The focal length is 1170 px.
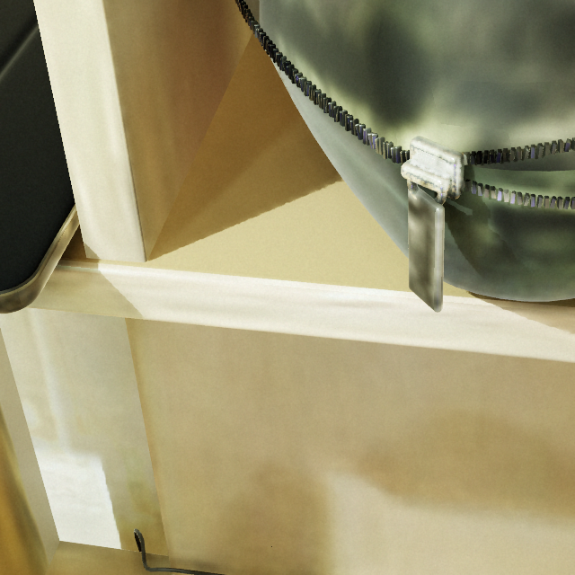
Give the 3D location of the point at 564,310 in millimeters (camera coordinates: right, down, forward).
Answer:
(68, 6, 285)

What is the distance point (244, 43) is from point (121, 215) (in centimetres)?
11.3

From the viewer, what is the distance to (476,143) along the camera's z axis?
21.0cm

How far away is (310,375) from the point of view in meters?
0.65

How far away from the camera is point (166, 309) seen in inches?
12.24

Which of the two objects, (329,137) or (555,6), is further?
(329,137)

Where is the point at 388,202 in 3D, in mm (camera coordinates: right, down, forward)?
(22, -18, 252)

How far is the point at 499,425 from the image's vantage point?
64.1 cm

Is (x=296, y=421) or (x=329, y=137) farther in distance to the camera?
(x=296, y=421)

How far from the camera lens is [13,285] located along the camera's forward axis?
28.5 cm

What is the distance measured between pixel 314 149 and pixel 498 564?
0.45 meters

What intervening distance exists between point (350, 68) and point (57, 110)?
0.08 metres

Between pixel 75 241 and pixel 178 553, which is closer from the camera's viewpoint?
pixel 75 241

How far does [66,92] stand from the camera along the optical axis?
0.28 meters

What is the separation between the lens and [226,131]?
35.2cm

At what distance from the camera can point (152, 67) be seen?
297 millimetres

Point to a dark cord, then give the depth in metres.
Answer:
[136, 534], 0.837 metres

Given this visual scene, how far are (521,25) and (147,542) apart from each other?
740mm
